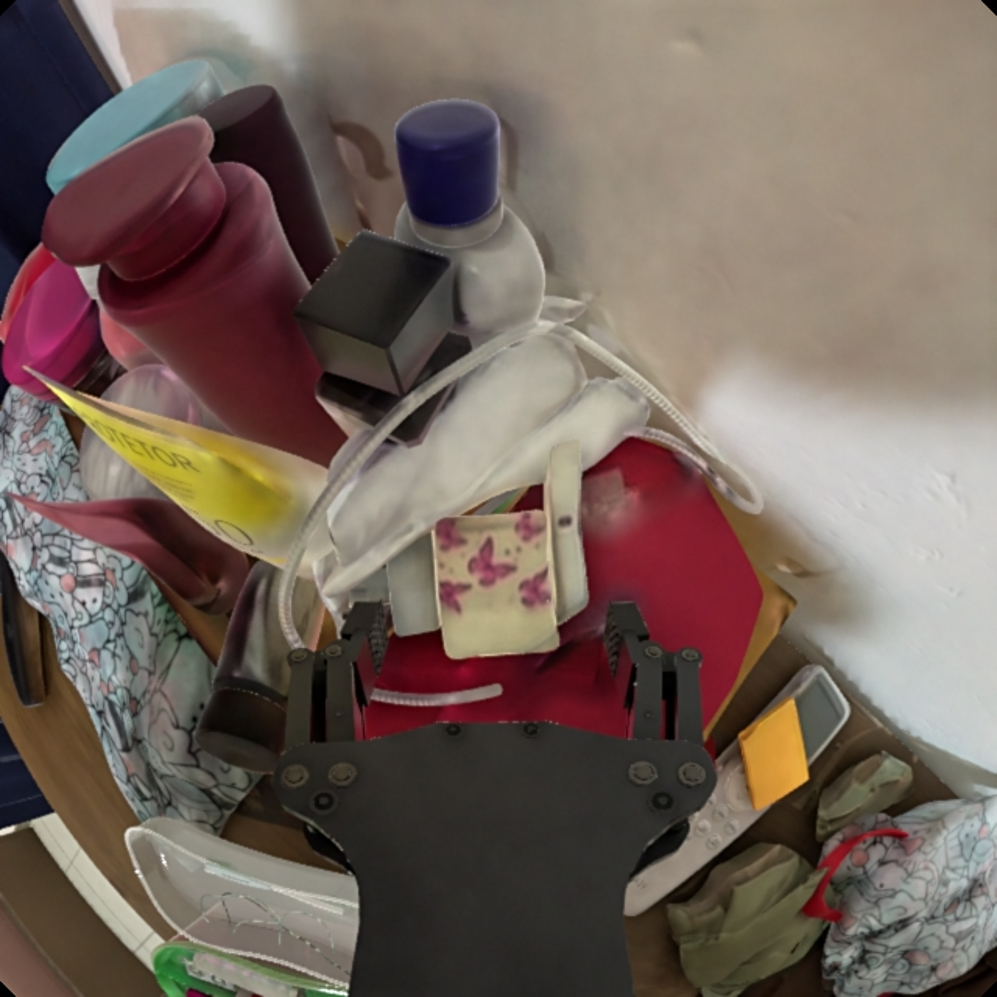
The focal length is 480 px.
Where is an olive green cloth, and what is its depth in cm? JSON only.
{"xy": [740, 919], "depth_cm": 16.1}
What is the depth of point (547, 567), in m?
0.15
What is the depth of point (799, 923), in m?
0.16
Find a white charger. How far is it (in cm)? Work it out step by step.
Position in the image: (465, 591)
Edge pixels: (459, 515), (546, 650)
Apparent span = sqrt((546 - 459)**2 + (650 - 515)**2) = 161 px
Actual span ~ 5.1 cm
Depth = focal length * actual span / apparent span = 480 * 5.1 / 161 = 15.2 cm
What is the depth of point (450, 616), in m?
0.15
